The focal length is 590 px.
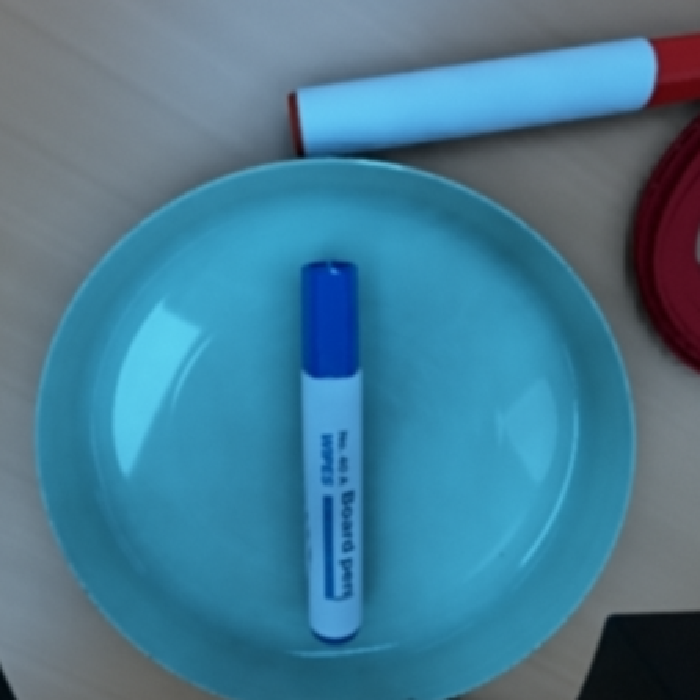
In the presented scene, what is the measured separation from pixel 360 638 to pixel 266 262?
0.464ft

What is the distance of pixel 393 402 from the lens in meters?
0.192

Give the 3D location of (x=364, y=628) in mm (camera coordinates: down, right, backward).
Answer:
(102, 5, -218)

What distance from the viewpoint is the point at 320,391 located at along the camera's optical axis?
169 millimetres

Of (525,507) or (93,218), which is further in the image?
(525,507)

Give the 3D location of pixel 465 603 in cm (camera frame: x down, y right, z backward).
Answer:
(9.1, 4.1, -21.6)

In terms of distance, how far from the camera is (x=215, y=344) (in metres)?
0.182

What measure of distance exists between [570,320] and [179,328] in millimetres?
118

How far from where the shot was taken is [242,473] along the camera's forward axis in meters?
0.196

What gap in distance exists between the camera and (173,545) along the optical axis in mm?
204

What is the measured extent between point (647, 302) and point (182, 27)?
0.159 meters

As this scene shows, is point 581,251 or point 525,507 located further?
point 525,507

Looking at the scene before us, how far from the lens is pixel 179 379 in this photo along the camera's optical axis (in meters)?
0.185

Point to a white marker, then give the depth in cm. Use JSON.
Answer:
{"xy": [594, 74], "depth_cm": 15.3}

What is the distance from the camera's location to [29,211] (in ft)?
0.567

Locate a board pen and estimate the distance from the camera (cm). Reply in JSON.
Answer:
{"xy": [327, 504], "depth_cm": 18.0}

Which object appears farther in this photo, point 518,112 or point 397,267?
point 397,267

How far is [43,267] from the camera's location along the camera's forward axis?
0.178m

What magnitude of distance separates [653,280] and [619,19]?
7.4cm
